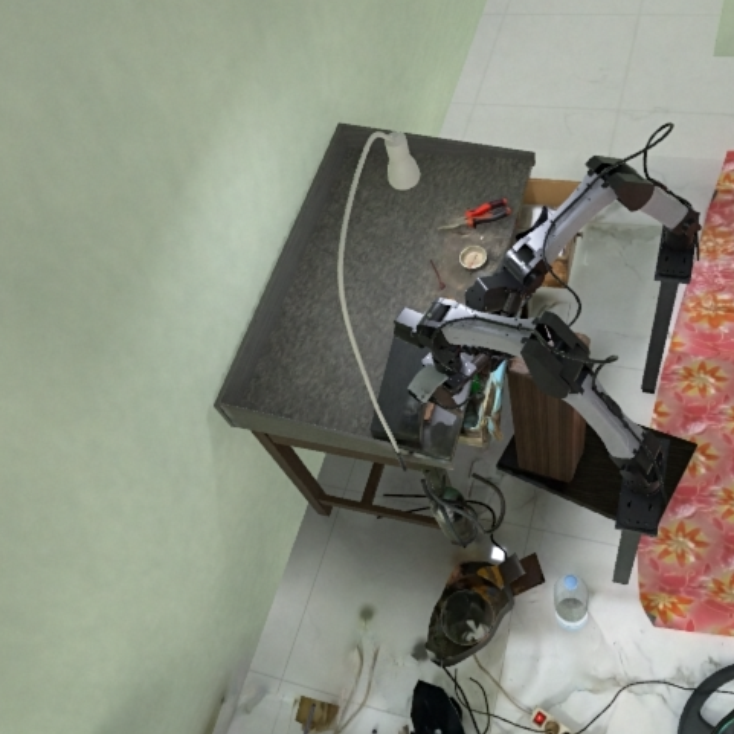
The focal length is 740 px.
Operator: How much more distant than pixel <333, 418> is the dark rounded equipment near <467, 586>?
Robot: 30cm
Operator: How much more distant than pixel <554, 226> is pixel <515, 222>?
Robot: 48cm
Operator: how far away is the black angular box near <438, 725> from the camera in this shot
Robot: 190cm
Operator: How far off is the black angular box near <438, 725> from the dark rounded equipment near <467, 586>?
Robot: 36cm
